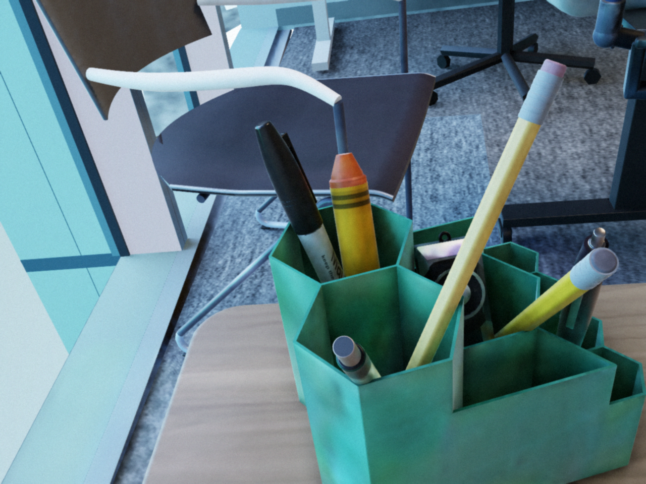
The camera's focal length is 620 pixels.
what's the real distance the retractable pen seen at (364,373) to the yellow marker seen at (344,199)
Report lengths in centimetres. Return JSON.
Answer:
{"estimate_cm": 9.5}
what's the real distance the spot at (69,54) to the yellow pencil seen at (529,128)
Report lengths in centimetres. Return JSON.
Answer:
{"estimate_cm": 102.3}
what's the real distance the spot at (553,243) to the spot at (105,369)
Report lengths in centimetres. Return JSON.
Answer:
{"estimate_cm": 110.6}
what's the real distance the spot at (304,307) to the spot at (246,392)
Report lengths in centimetres. Return JSON.
Answer:
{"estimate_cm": 8.2}
what's the real distance the spot at (547,234) to the spot at (281,85)
Report lengths in centimetres. Return JSON.
Answer:
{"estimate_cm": 76.4}
Camera-to-yellow marker seen at (344,199) range, in centimetres? Return JSON.
Answer:
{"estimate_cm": 25.6}
the depth at the yellow pencil seen at (529,128), in centimetres? Return JSON.
Answer:
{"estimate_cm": 18.6}
What depth would a depth sensor at the camera report for the spot at (105,369), in centimetres? Return JSON.
Answer:
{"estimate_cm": 137.6}
